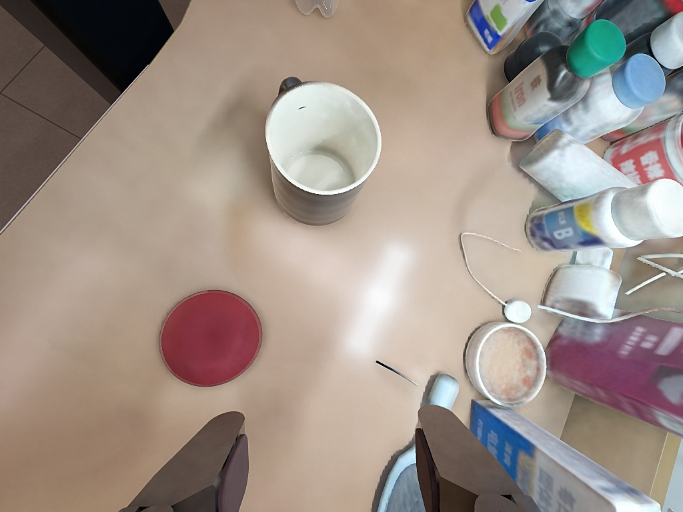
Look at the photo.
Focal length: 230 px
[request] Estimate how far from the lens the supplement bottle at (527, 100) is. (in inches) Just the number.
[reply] 10.3
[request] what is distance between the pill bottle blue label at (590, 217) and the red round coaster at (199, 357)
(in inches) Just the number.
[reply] 16.6
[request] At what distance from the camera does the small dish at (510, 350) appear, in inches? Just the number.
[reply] 11.0
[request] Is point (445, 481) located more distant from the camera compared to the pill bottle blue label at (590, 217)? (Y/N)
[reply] N
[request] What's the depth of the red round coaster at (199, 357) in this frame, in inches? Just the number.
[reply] 9.0
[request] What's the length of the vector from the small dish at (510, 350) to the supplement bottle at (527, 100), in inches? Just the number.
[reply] 11.5
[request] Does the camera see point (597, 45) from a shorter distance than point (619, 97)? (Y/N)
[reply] Y
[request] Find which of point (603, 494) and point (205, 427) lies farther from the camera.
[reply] point (603, 494)
